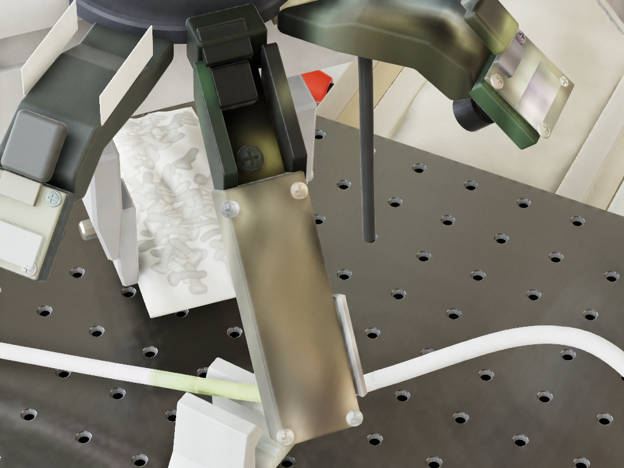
Between the point at (x=609, y=314) and the point at (x=345, y=427), the one lying at greater depth is the point at (x=609, y=314).
The point at (x=37, y=120) sits 57 centimeters from the camera.
Judging by eye, the point at (x=25, y=249) is 57 centimeters from the camera.
The range from the camera to the white cable at (x=444, y=354) is 66 centimeters.
